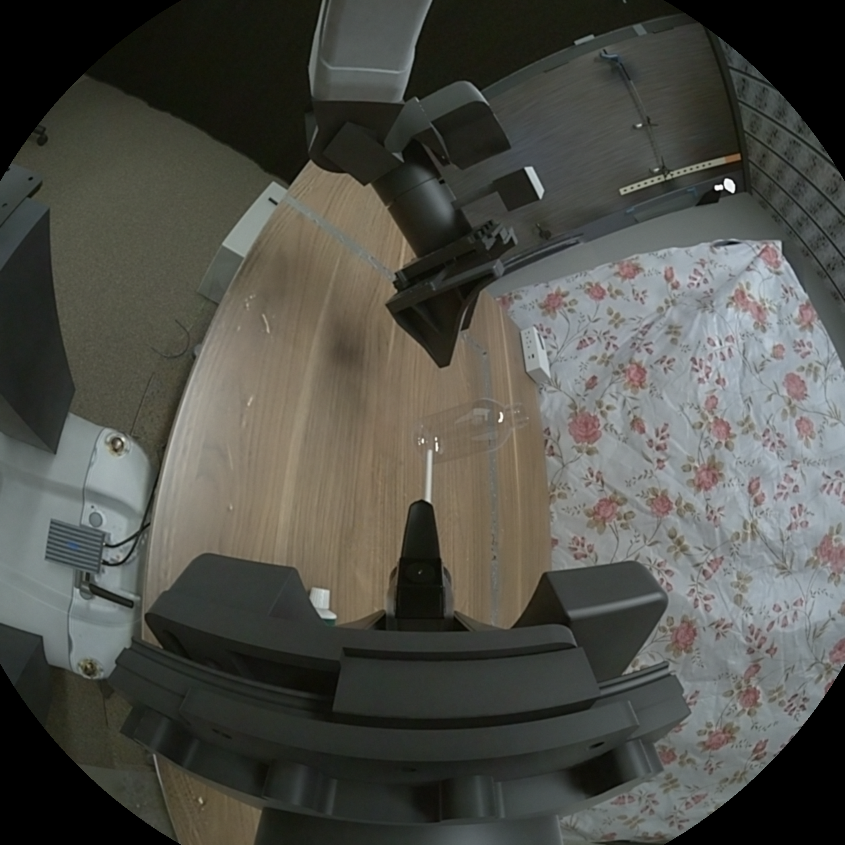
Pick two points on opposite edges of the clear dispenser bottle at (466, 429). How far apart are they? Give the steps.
Actual size ~ 13.9 cm
Edges: (411, 443), (527, 414)
Size in the image = sqrt((527 - 411)**2 + (443 - 414)**2) = 120 px
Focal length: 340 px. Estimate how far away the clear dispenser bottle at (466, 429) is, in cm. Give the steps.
Distance = focal length * actual size / size in the image = 340 * 13.9 / 120 = 39.4 cm
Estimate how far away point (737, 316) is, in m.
0.525
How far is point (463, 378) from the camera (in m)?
0.549
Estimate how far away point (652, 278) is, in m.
0.701
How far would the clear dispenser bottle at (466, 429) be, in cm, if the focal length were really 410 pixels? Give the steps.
Distance = focal length * actual size / size in the image = 410 * 13.9 / 120 = 47.5 cm
